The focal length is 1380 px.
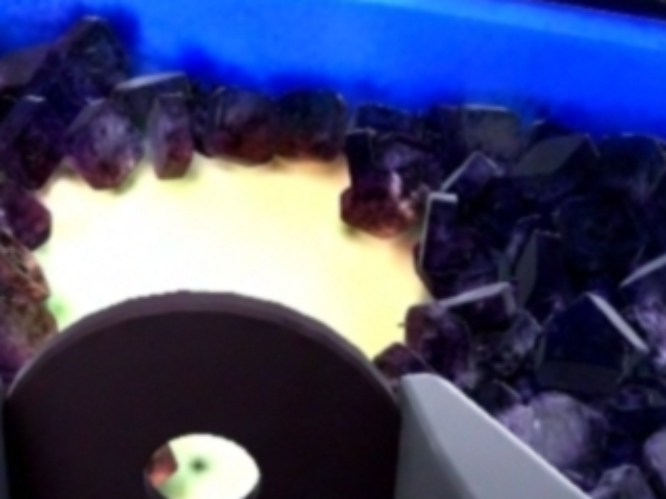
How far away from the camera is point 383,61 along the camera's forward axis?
393 millimetres

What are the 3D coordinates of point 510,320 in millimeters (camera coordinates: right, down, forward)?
(46, 19, 362)

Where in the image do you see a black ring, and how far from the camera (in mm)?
(303,433), 92 mm

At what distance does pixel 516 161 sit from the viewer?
15.92 inches

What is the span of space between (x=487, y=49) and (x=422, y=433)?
1.044 feet

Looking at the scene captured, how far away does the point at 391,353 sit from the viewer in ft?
1.111

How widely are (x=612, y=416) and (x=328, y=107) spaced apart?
0.376 ft

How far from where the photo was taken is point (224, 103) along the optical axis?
1.248 ft

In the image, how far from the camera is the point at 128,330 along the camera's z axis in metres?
0.088

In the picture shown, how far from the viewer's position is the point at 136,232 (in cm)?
36.8

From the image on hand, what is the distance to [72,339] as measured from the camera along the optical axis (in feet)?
0.289

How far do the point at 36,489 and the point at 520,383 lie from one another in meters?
0.276

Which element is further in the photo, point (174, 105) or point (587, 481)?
point (174, 105)

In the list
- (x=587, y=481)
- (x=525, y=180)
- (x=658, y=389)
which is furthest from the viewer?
(x=525, y=180)

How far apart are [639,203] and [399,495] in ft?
0.987

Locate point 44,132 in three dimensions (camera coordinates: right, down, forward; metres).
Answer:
(-0.077, -0.031, 0.365)

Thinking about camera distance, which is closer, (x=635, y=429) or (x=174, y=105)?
(x=635, y=429)

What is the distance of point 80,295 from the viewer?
0.352 m
